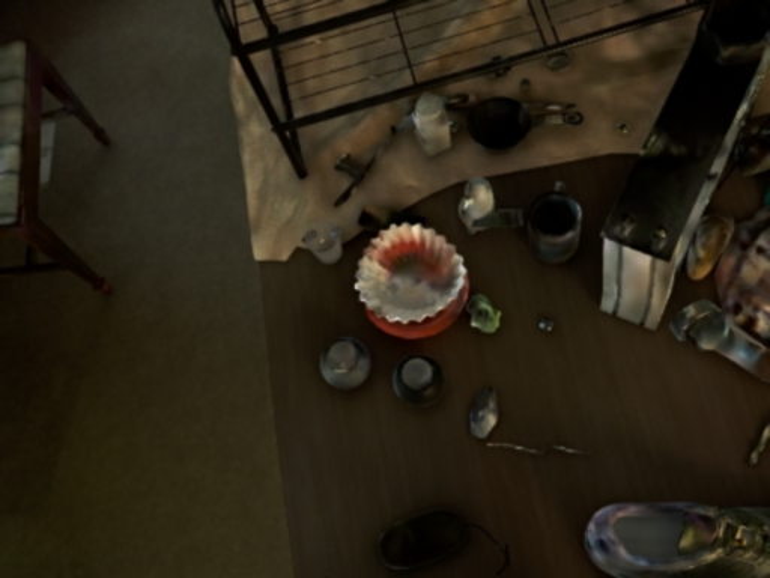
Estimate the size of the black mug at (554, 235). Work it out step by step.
Real span ≈ 10.7 cm
Edge pixels: (554, 189), (554, 263)
Apparent span = 263 − 189 = 74 px
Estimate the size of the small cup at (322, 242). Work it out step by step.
Real span ≈ 6.0 cm
Edge pixels: (322, 219), (322, 261)
Apparent span = 261 − 219 = 42 px
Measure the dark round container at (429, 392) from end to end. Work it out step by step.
Real span ≈ 6.8 cm
Edge pixels: (419, 354), (419, 406)
Apparent span = 406 − 354 = 52 px
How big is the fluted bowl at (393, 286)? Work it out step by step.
Real span ≈ 14.2 cm
Edge pixels: (379, 317), (438, 234)
Apparent span = √((438 − 379)² + (317 − 234)²) = 102 px
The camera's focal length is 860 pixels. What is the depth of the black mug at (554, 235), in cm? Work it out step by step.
Distance = focal length × real span / apparent span = 860 × 10.7 / 74 = 124.4 cm
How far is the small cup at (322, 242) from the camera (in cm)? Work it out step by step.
Distance = focal length × real span / apparent span = 860 × 6.0 / 42 = 122.9 cm
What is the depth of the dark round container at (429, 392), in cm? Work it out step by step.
Distance = focal length × real span / apparent span = 860 × 6.8 / 52 = 112.5 cm
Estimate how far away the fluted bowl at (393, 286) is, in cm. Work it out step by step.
Distance = focal length × real span / apparent span = 860 × 14.2 / 102 = 119.7 cm
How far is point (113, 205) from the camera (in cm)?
232.0
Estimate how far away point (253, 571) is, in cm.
189.4
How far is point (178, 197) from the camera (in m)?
2.29
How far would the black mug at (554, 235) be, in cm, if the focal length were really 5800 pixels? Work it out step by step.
Distance = focal length × real span / apparent span = 5800 × 10.7 / 74 = 838.6 cm
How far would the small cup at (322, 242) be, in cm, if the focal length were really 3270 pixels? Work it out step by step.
Distance = focal length × real span / apparent span = 3270 × 6.0 / 42 = 467.1 cm
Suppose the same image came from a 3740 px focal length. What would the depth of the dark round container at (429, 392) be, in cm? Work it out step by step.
Distance = focal length × real span / apparent span = 3740 × 6.8 / 52 = 489.1 cm
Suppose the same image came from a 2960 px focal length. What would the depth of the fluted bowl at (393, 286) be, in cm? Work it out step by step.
Distance = focal length × real span / apparent span = 2960 × 14.2 / 102 = 412.1 cm
